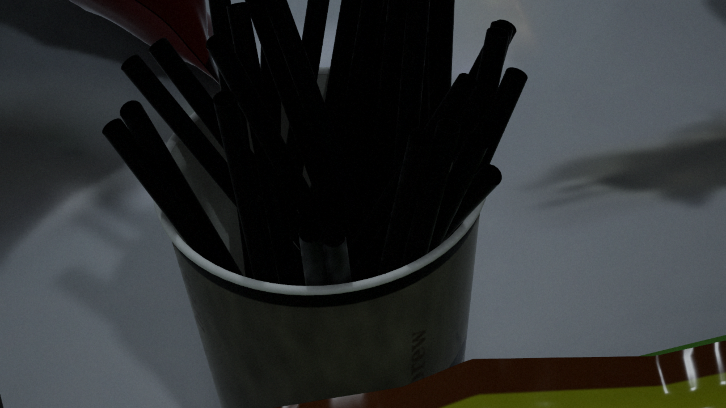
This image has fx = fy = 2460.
From the lens, the black straw near (x=161, y=50) is about 532 millimetres away.
Relative to the camera, the point at (x=279, y=332) sits at a depth of 517 millimetres.
Seen from the camera, the point at (x=379, y=93) lies at a depth of 541 millimetres.
The distance between the lens and the point at (x=260, y=335) is 521 millimetres.
